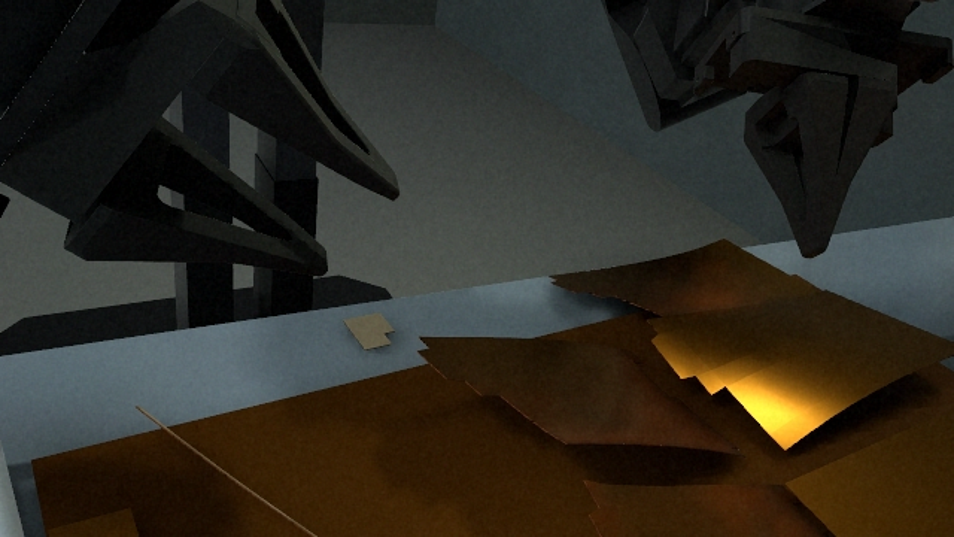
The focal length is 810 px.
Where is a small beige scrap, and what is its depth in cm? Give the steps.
Position in the image: (371, 328)
Edges: (353, 335), (391, 327)
Span in pixels = √((391 − 353)² + (335 − 327)²) = 39 px
True span ≈ 1.9 cm
Depth = focal length × true span / span in pixels = 810 × 1.9 / 39 = 39.5 cm
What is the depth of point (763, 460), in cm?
34.0
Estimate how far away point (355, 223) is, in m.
2.081
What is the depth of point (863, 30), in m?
0.364
